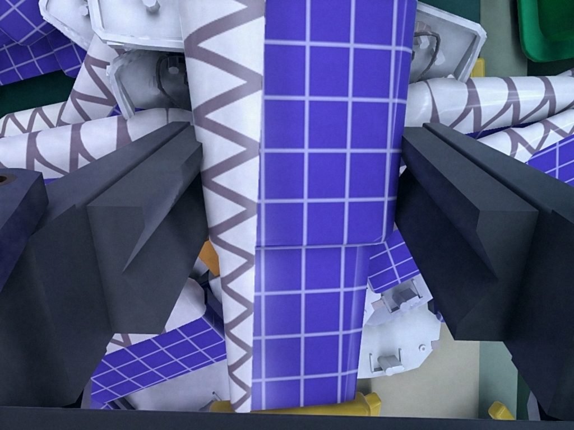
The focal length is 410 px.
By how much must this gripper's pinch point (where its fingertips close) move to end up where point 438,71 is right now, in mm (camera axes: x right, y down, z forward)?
(44, -33, 22)

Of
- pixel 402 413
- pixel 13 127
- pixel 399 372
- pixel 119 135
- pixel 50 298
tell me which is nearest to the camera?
pixel 50 298

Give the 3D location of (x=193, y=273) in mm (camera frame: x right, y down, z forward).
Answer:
(-37, 24, 166)

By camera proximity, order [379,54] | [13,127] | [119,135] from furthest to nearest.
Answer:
[13,127]
[119,135]
[379,54]

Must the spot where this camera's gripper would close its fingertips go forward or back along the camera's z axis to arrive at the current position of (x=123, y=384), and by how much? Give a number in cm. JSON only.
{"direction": "forward", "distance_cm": 6.1}

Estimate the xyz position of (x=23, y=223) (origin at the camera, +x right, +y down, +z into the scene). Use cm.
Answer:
(-2.5, 0.1, 4.0)

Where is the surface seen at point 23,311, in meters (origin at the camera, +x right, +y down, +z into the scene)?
(-0.029, 0.011, 0.046)

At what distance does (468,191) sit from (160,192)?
0.149ft

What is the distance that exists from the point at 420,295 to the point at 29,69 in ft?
0.713

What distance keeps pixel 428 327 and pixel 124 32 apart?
212 millimetres

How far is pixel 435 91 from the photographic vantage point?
0.128 metres

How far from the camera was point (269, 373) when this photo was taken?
0.329 feet

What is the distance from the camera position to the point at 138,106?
0.125 metres

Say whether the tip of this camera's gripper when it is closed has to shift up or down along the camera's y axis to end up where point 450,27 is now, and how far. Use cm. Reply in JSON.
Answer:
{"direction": "up", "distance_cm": 3.9}

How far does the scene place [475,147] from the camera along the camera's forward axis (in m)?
0.081

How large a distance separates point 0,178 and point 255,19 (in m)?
0.056

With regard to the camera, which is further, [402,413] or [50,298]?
[402,413]

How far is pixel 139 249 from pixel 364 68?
0.059 meters

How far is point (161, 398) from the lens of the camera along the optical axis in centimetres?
22.8

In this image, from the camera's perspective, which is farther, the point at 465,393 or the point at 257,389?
the point at 465,393

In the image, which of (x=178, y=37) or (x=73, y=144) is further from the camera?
(x=73, y=144)

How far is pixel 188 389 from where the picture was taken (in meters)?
0.232

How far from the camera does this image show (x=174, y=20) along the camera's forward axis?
0.095 m

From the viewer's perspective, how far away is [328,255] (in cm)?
9.7

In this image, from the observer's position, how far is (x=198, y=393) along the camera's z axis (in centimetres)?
23.5

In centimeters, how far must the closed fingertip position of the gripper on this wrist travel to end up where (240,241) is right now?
3.1
